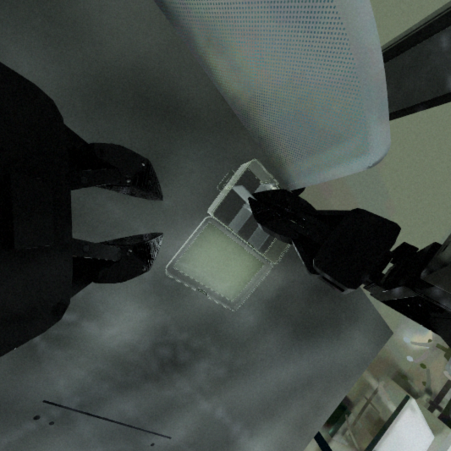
Lateral shift needed to align the end effector with the clear plastic box located at 206,250?
Answer: 0.025 metres right
Measure the sideways offset of the point at 346,222 from the jaws.
Answer: 0.198 metres right
How far must the fingertips go to be at the point at 193,371?
Answer: 0.370 metres
Looking at this wrist-camera photo, should the end effector go up or down to be pointed right at the clear plastic box located at 206,250?
Answer: down
